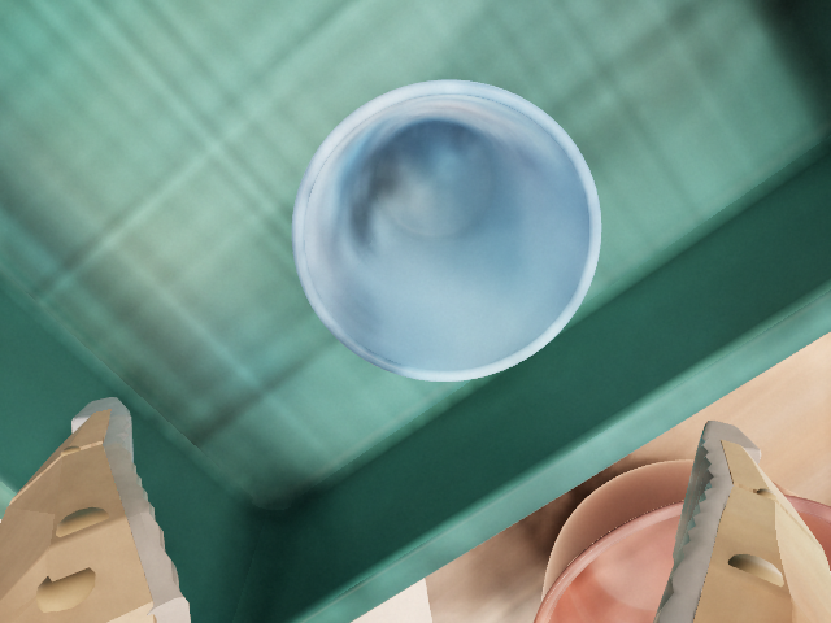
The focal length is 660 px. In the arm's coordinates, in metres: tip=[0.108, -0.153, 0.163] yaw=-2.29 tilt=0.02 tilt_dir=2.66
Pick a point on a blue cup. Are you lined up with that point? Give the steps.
Blue cup: pixel (396, 265)
Going straight down, the gripper lands at: (415, 289)
Gap right in the picture ≈ -0.006 m
Gap up in the picture ≈ 0.020 m
Picture right, in the arm's axes = (cos(yaw), sin(yaw)) = (cos(-2.29), sin(-2.29)) = (-0.659, -0.752)
Picture up, in the arm's axes = (-sin(yaw), cos(yaw)) = (0.752, -0.659)
Move = gap right × picture right + gap up × picture up = -0.006 × (-0.659, -0.752) + 0.020 × (0.752, -0.659) = (0.019, -0.009) m
New position = tip + move = (0.108, -0.153) + (0.019, -0.009) = (0.127, -0.162) m
Length of the move = √(0.019² + (-0.009)²) = 0.021 m
Lined up (within 0.02 m)? 0.021 ≥ 0.02, so no
